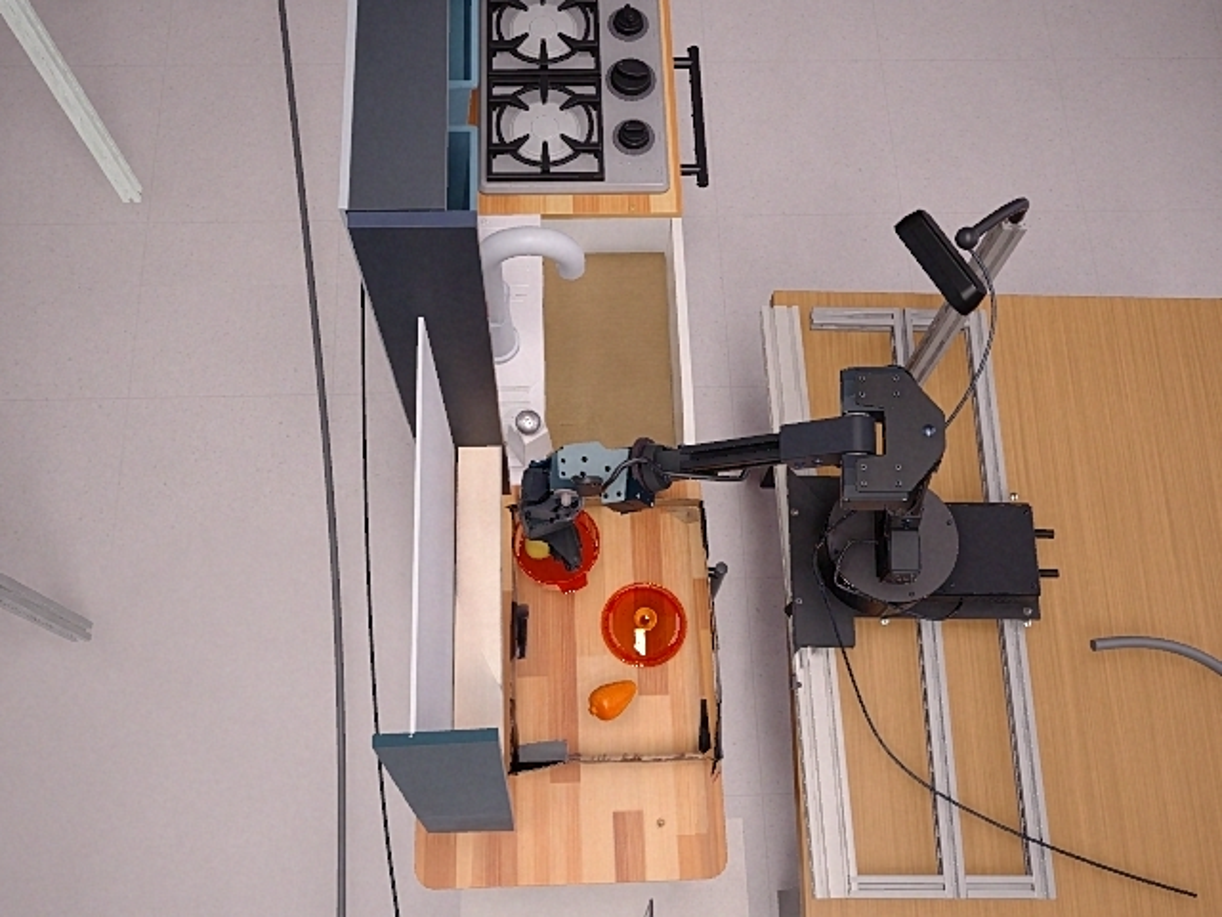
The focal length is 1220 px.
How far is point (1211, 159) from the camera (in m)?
2.070
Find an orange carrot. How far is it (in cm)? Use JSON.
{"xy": [606, 696], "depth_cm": 115.6}
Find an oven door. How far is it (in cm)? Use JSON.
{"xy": [703, 169], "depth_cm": 146.9}
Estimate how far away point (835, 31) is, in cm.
213.6
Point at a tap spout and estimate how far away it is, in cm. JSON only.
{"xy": [501, 249], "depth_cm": 111.4}
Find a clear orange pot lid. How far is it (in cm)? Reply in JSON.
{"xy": [646, 635], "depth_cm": 119.5}
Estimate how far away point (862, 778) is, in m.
1.179
